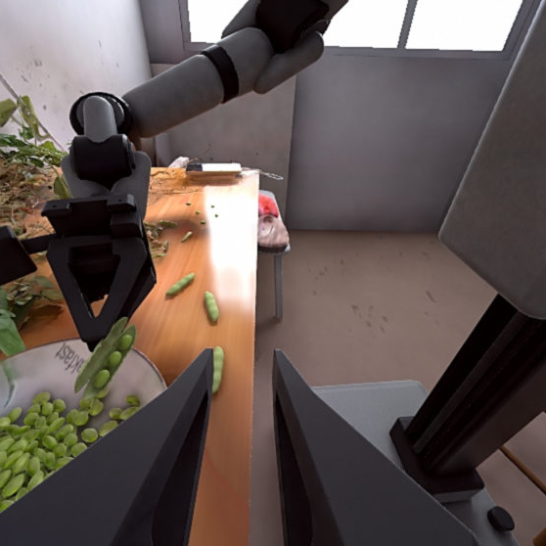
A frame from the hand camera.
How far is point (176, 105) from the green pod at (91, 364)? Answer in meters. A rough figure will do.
0.30 meters
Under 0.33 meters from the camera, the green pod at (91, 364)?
yes
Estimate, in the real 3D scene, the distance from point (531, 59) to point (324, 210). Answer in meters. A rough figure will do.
1.77 meters
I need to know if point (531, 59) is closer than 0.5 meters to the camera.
yes
